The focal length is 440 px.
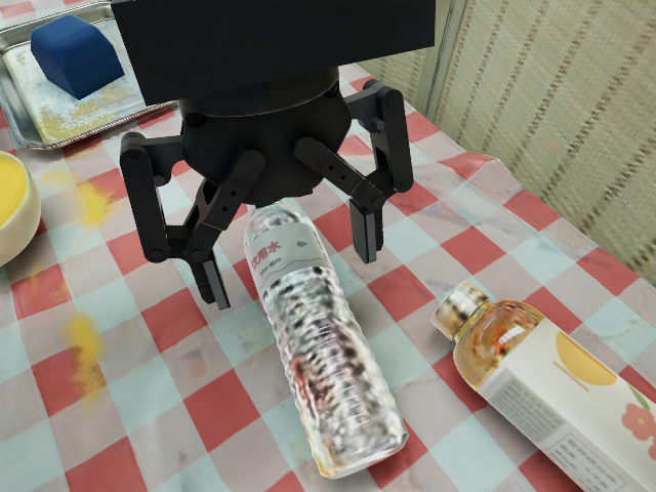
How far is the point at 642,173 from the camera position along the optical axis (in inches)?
15.56

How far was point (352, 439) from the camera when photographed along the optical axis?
0.233 meters

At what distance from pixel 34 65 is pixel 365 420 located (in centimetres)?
55.4

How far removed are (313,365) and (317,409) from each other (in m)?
0.024

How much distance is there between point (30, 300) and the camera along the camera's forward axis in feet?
1.101

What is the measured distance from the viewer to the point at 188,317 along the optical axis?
0.332 metres

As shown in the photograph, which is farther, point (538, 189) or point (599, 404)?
point (538, 189)

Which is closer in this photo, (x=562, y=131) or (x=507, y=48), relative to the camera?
(x=562, y=131)

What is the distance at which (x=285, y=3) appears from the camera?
4.69 inches

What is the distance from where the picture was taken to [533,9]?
480 millimetres

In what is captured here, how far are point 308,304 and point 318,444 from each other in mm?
81

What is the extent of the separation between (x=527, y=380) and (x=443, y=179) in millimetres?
202

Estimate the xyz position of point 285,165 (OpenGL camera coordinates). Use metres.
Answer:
(-0.021, 0.040, -0.217)

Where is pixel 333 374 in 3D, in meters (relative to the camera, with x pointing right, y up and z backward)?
(0.003, -0.074, -0.252)

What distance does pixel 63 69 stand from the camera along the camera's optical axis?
0.449 m

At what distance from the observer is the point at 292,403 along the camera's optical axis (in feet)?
0.977

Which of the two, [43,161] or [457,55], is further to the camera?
[457,55]
